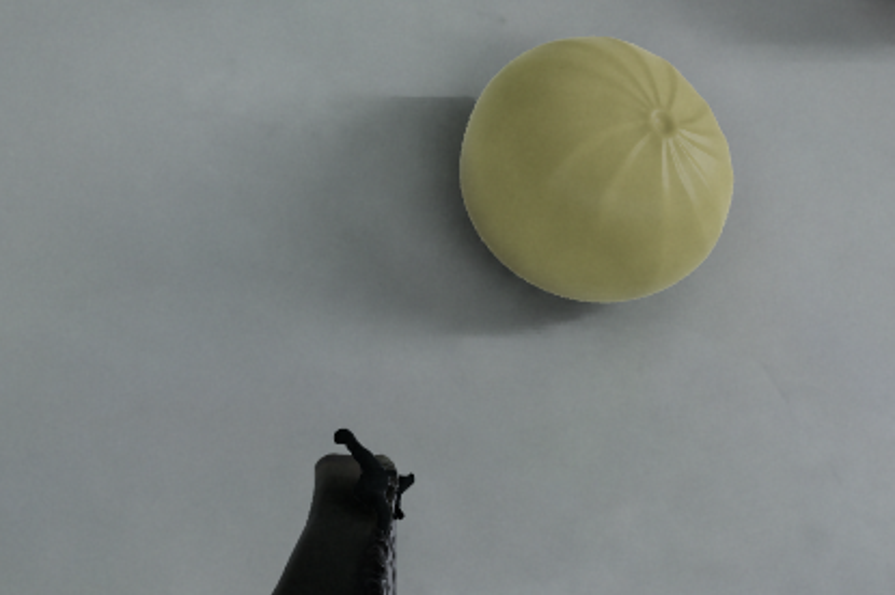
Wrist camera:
(1) What's the yellow bun at x=596, y=214's width in millimeters? Leave out the unit.
Solution: 54
